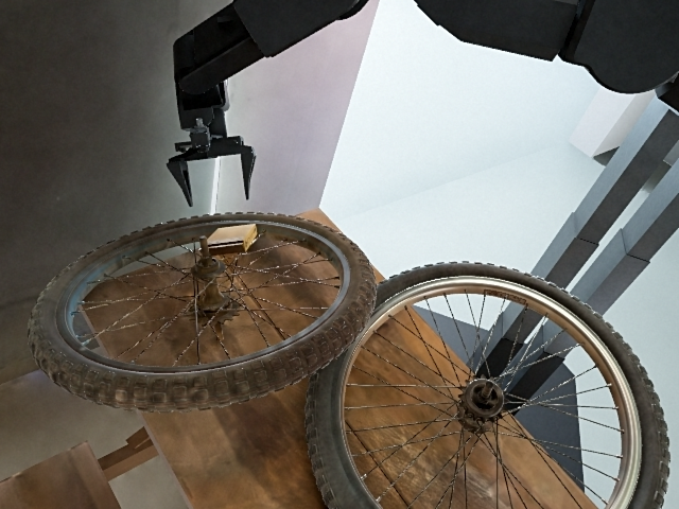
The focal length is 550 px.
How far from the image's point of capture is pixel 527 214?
2.566 metres

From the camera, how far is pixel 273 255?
3.376 ft

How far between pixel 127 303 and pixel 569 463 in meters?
1.161

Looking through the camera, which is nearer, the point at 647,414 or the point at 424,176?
the point at 647,414

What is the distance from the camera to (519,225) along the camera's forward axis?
2493 millimetres

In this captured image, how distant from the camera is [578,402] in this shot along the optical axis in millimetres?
1860

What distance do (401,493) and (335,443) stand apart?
121 mm

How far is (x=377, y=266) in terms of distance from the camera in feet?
6.911

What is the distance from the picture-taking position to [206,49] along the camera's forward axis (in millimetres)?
756

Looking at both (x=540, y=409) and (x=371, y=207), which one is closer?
(x=540, y=409)

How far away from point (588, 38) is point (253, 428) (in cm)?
66.4

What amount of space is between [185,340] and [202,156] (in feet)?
0.982

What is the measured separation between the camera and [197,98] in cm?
84.0

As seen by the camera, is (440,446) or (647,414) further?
(440,446)

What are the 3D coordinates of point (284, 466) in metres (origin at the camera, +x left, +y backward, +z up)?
(0.076, -0.755, -0.293)

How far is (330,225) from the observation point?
1.122m

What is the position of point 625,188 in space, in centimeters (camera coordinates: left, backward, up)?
(-46.4, -88.6, 10.8)
